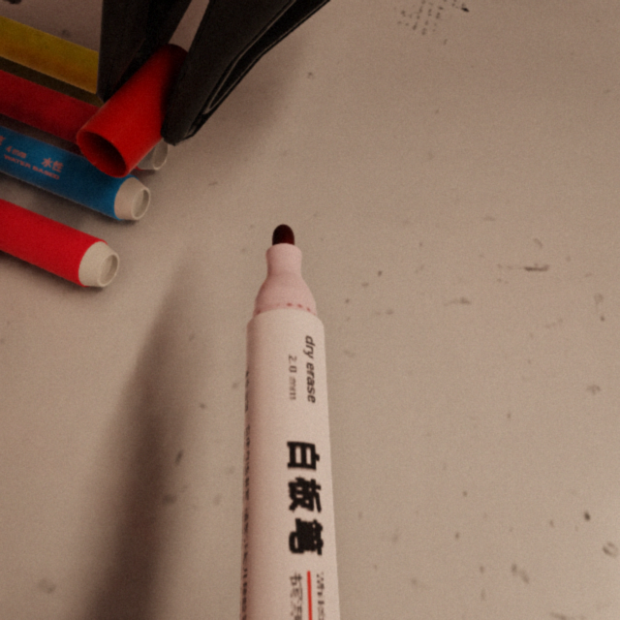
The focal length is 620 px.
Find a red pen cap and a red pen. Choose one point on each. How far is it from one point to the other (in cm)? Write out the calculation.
Red pen cap: at (130, 114), depth ≈ 16.0 cm
Red pen: at (71, 259), depth ≈ 18.5 cm
Gap in the image plane ≈ 4.3 cm
Depth gap = 18.5 - 16.0 = 2.5 cm
Distance = √(gap in the image plane² + depth gap²) = √(4.3² + 2.5²) = 5.0 cm
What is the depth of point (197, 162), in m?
0.23
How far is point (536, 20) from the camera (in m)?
0.29
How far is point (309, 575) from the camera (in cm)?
9.4
